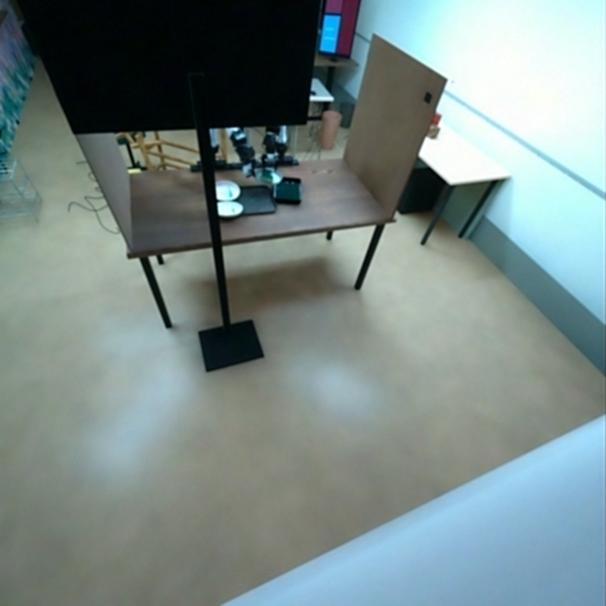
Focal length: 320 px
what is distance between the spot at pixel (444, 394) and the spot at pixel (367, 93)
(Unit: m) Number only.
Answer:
2.10
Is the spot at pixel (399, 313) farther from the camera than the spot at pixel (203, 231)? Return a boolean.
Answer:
True
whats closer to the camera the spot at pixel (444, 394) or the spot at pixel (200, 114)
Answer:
spot at pixel (200, 114)
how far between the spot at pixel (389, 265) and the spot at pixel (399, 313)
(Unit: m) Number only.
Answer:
0.55
